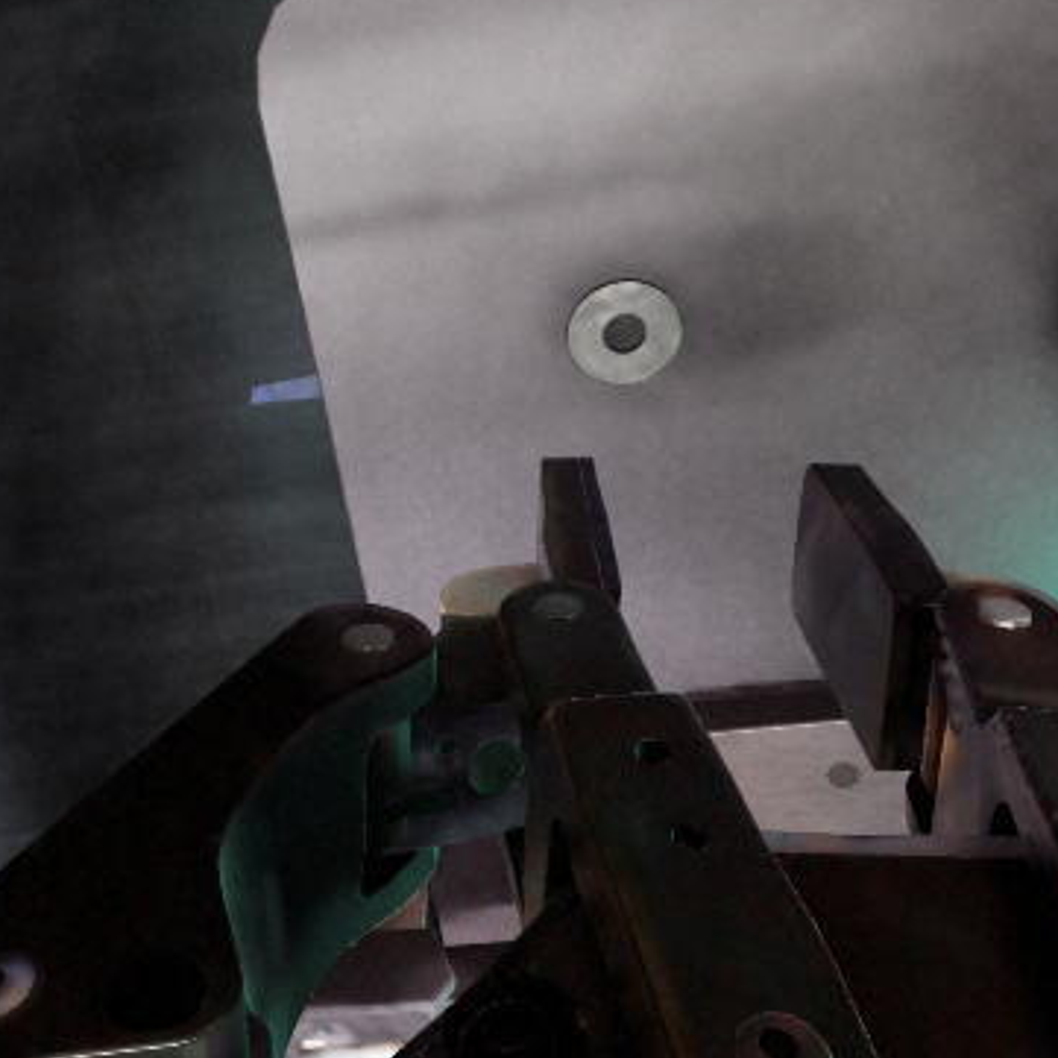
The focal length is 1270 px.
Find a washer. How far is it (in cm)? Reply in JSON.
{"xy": [622, 297], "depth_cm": 21.6}
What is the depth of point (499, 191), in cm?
21.3
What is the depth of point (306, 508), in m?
1.182
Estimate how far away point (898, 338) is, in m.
0.217
